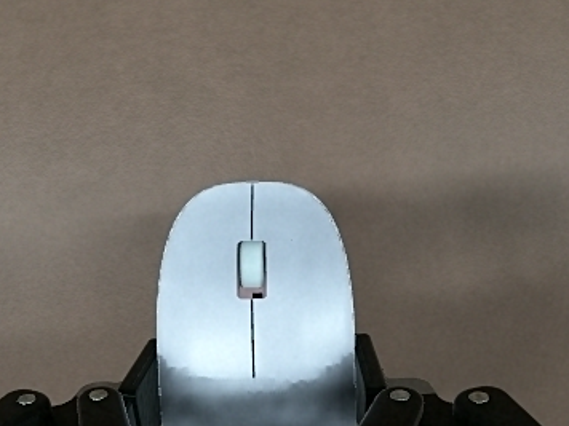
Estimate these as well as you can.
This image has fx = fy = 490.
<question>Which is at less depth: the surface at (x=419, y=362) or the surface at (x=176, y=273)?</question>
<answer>the surface at (x=176, y=273)</answer>
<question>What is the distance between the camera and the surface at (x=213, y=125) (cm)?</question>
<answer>~22.3 cm</answer>
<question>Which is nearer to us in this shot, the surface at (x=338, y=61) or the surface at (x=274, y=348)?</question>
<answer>the surface at (x=274, y=348)</answer>
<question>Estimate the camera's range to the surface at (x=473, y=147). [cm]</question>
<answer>~22.8 cm</answer>
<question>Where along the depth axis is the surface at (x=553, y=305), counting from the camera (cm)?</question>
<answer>~22.8 cm</answer>
